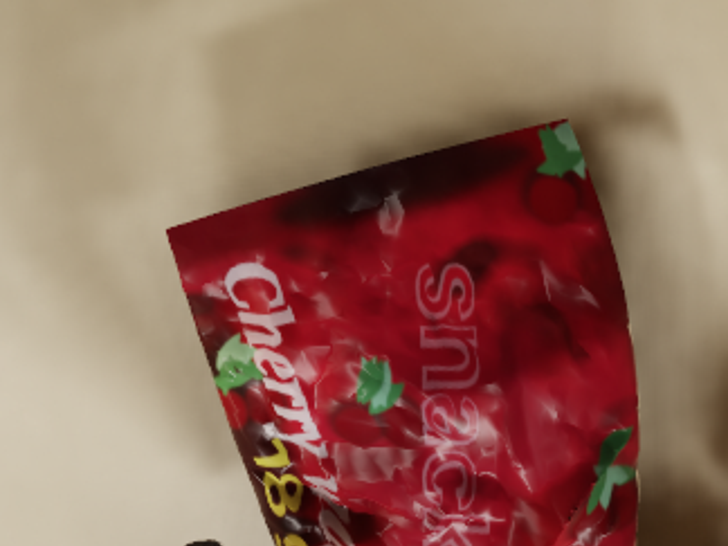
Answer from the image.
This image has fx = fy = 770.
Camera-to-red crumpled wrapper seen at (508, 517) range in centimeters? Leave out the unit.
=> 8.3
Does the point at (612, 151) sit beyond the 15 centimeters mark from the camera? Return a boolean.
=> false
How far into the scene is the point at (650, 198), counting from the camera in centimeters? Leave out the unit.
=> 9.1
The point at (526, 3) closer than the point at (41, 542)? Return a boolean.
=> true
Camera distance of the point at (463, 542) in centimeters? Leave out the unit.
=> 8.4
Could you tell me how far apart the point at (41, 542) and the red crumpled wrapper seen at (508, 517) really are in centimeters? Leave out the unit.
=> 7.8
What distance is the point at (180, 61) from the camera at in centimeters? Leave out the unit.
=> 9.1
